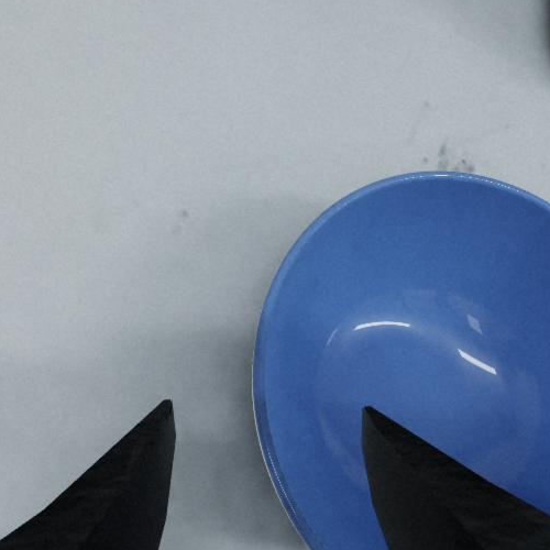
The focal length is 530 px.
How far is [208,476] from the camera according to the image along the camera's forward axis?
178 mm

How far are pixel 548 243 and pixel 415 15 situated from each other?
15.7 cm

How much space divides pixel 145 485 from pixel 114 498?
13 millimetres

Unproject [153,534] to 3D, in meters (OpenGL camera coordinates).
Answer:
(-0.023, -0.049, -0.098)

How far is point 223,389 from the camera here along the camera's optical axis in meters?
0.19

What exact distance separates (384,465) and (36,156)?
17.4cm

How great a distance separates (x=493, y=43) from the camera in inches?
10.95

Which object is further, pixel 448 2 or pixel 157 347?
pixel 448 2

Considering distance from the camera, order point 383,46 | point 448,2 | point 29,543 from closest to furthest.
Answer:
1. point 29,543
2. point 383,46
3. point 448,2

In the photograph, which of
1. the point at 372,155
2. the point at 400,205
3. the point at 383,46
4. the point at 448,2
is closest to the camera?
the point at 400,205

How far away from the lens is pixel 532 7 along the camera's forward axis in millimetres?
294

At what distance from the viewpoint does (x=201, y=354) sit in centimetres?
19.2

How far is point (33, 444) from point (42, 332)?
0.122ft

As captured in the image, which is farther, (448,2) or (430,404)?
(448,2)

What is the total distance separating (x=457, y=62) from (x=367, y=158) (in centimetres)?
8.1

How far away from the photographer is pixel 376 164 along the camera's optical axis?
23.6 cm

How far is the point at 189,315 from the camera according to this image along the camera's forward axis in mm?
196

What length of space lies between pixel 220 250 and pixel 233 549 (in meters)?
0.11

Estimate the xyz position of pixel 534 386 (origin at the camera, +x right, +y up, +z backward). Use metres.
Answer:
(0.095, -0.041, -0.192)

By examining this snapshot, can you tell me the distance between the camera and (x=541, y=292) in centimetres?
18.7

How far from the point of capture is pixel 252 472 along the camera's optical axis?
182 mm

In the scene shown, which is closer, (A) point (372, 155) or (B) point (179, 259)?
(B) point (179, 259)

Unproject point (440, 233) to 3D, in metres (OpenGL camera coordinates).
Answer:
(0.059, 0.015, -0.187)
